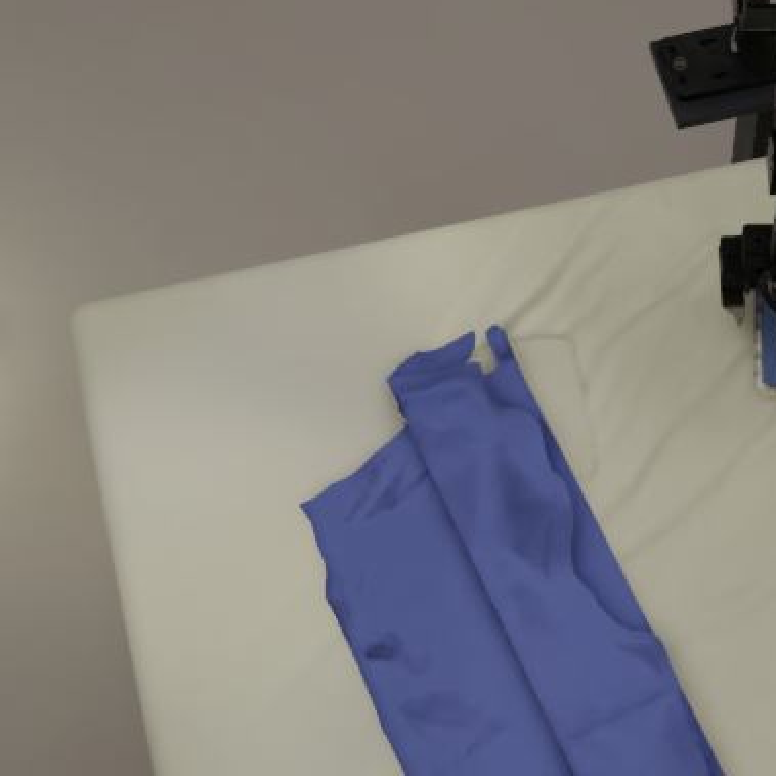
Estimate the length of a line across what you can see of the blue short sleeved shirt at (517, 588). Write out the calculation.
Actual size ≈ 23.4 cm
Edge pixels: (358, 669), (607, 544)
Size in the image = √((607 − 358)² + (669 − 544)²) = 279 px
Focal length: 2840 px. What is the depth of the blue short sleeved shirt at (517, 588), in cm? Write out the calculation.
Distance from the camera = focal length × actual size ÷ size in the image = 2840 × 23.4 ÷ 279 = 238.2 cm
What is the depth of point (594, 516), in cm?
240.1
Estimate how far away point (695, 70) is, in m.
2.623
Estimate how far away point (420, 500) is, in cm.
240.5
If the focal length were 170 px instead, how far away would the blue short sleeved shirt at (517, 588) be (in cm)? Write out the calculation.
Distance from the camera = focal length × actual size ÷ size in the image = 170 × 23.4 ÷ 279 = 14.3 cm
